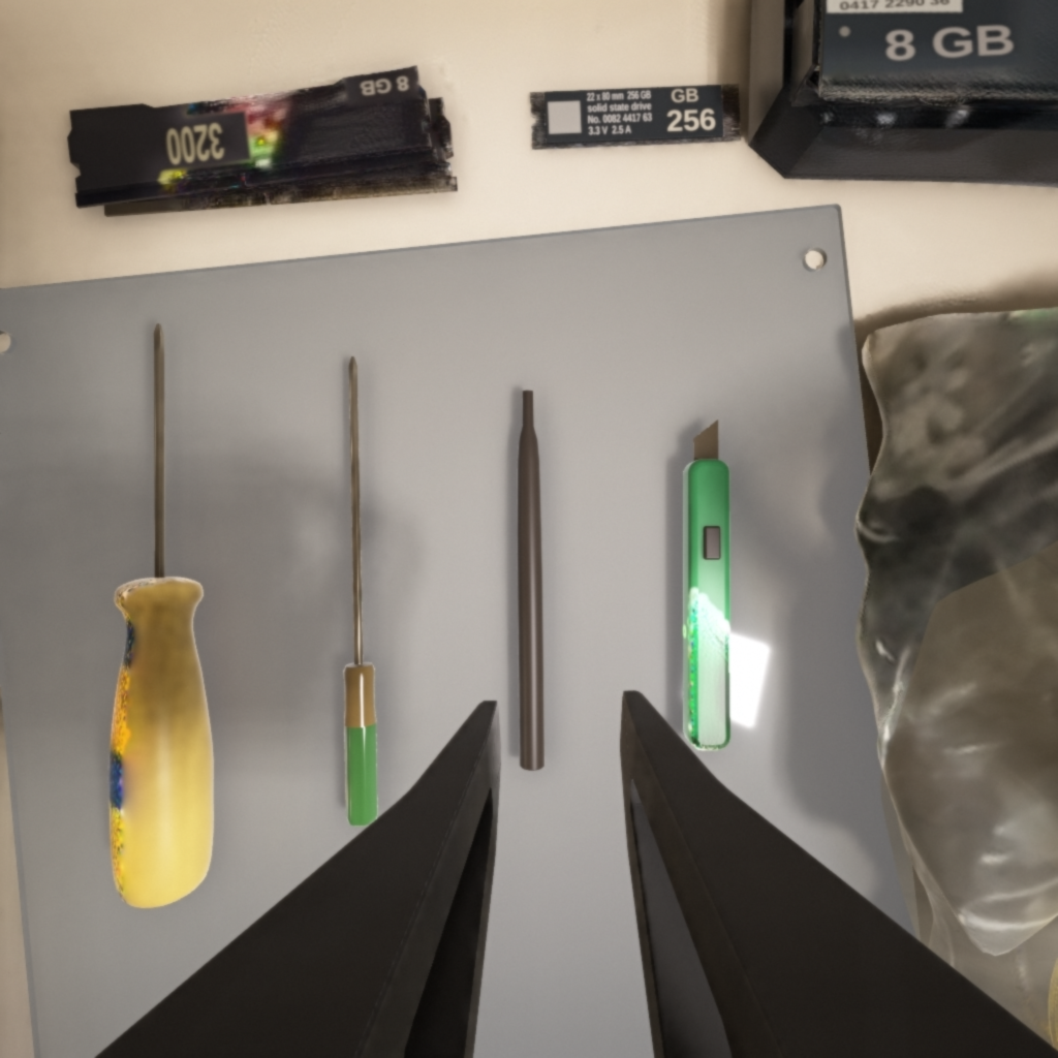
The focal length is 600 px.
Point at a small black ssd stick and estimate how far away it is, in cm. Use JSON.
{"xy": [638, 126], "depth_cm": 22.8}
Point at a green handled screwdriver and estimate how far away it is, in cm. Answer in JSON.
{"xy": [361, 708], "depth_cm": 21.4}
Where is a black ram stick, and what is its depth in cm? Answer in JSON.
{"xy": [127, 165], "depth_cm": 21.8}
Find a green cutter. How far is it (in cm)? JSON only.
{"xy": [711, 734], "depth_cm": 21.2}
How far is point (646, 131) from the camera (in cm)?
22.8
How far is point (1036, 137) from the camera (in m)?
0.203
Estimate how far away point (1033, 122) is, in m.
0.198
